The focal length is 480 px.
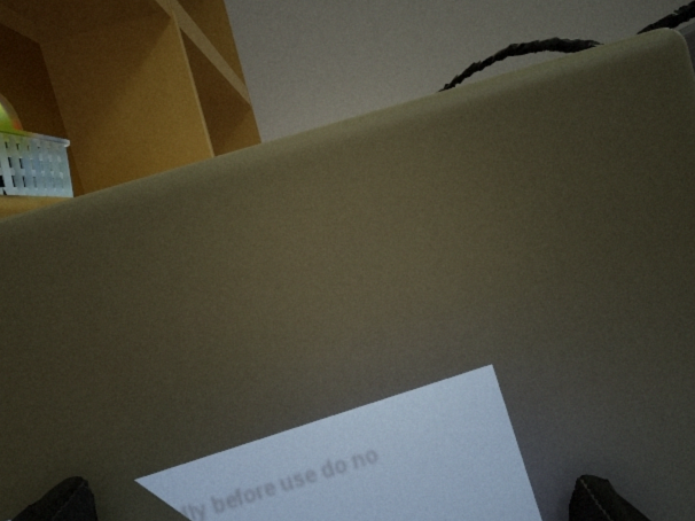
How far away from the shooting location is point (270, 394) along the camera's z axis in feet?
0.31

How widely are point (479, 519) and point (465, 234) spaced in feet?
0.18

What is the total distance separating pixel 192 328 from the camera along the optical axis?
0.306 ft

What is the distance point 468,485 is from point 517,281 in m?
0.04

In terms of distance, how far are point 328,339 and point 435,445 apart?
29mm

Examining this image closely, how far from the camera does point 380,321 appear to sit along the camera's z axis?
0.09 meters

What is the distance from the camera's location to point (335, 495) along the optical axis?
94 mm

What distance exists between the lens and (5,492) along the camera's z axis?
0.314 feet

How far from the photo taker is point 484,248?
9.1 cm

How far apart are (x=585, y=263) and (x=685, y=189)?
0.076ft

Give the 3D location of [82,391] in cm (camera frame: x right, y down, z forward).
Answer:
(-5.2, 2.6, 9.4)

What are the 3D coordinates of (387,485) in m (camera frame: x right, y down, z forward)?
(0.008, 0.044, 0.094)

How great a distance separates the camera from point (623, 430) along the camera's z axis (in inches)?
3.65

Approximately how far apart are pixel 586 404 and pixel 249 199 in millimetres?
76

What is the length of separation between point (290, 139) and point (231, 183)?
14mm

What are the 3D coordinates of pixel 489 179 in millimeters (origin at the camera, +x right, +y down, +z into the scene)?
(27, -15, 91)

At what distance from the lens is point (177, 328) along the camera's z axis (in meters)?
0.09

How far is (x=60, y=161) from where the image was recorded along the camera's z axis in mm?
513
